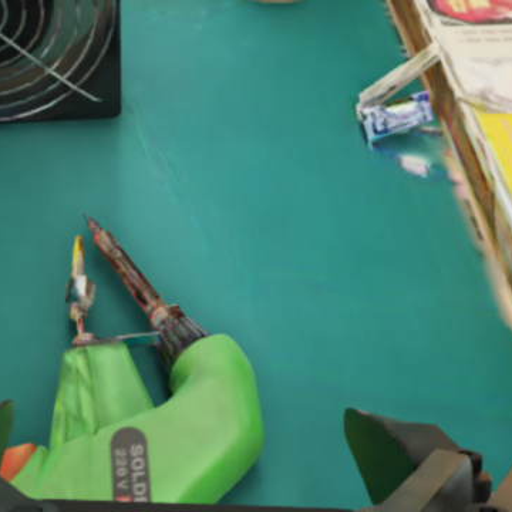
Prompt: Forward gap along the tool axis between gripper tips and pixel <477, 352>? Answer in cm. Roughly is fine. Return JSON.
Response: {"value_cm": 8}

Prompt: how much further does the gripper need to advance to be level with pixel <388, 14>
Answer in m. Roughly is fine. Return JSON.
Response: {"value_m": 0.23}

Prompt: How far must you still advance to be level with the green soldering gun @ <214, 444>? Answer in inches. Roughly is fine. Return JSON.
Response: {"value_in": 1}

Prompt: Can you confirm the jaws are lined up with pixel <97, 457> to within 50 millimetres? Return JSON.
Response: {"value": true}

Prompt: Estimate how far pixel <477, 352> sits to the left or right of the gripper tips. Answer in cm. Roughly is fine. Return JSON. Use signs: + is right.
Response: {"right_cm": 11}

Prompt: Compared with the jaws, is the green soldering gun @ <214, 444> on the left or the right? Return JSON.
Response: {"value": "right"}

